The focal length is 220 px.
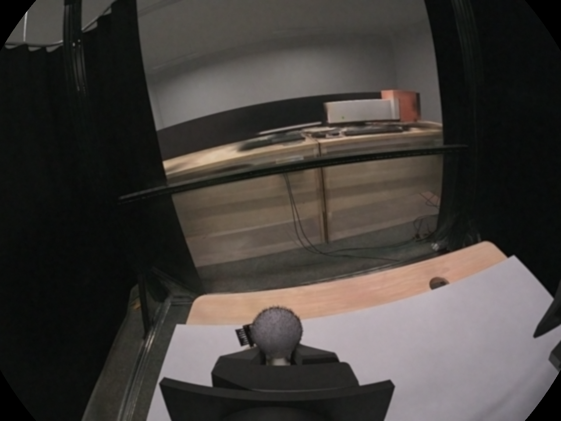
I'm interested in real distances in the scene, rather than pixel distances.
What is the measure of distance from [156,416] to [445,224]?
186.5 cm

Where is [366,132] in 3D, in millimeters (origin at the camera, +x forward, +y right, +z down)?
(1377, 588, -531)

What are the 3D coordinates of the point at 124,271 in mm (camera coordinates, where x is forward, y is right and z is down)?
(1380, -1209, 473)

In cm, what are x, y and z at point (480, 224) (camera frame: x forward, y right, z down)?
(122.8, 154.5, 11.0)

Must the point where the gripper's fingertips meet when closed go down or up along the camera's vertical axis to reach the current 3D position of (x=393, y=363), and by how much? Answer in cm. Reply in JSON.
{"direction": "down", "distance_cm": 11.1}

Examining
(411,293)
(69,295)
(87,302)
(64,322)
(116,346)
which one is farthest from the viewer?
(116,346)

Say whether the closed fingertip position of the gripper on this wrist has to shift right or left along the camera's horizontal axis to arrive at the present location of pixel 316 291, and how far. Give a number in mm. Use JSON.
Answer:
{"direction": "right", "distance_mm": 76}

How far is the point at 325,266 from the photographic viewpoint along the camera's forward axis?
1429mm

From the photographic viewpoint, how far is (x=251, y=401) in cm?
6.5

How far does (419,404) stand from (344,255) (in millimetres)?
1341

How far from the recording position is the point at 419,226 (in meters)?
1.60

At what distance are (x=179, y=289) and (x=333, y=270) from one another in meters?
0.99

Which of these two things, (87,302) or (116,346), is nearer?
(87,302)

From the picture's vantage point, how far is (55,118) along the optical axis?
77.5 cm

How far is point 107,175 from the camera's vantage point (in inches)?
36.89

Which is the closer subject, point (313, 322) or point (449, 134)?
point (313, 322)

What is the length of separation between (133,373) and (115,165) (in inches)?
48.38

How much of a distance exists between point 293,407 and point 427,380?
11.61 inches

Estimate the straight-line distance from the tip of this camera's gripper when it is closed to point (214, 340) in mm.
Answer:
240

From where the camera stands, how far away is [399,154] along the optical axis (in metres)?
0.96

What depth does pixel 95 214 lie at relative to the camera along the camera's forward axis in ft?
3.78

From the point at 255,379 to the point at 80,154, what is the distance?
5.276 feet

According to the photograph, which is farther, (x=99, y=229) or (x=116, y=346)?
(x=99, y=229)

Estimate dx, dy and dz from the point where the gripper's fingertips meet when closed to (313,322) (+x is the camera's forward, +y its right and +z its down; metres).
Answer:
(0.187, 0.059, 0.078)

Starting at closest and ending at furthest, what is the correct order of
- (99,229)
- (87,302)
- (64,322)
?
(64,322)
(87,302)
(99,229)

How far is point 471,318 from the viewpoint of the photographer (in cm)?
25.6

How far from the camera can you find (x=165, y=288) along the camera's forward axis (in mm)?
1440
